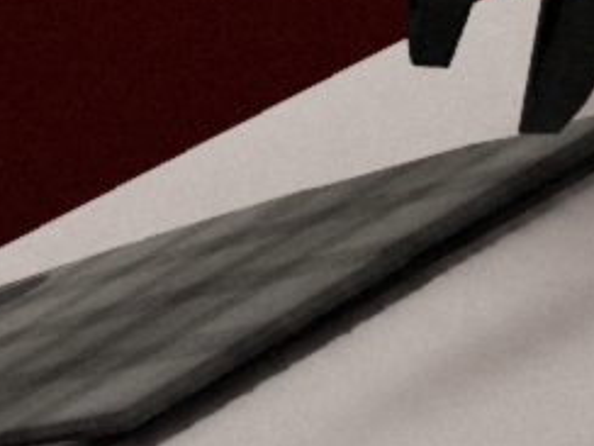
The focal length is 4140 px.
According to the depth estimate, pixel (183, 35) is 2.258m from the camera.
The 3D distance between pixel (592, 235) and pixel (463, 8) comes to 0.086m.
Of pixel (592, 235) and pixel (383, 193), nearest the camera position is pixel (592, 235).
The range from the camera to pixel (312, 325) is 0.834m.
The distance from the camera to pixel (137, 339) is 0.874m.
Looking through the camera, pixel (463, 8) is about 0.866m away.
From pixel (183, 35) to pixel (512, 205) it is 1.410m.
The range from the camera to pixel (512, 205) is 0.856m.
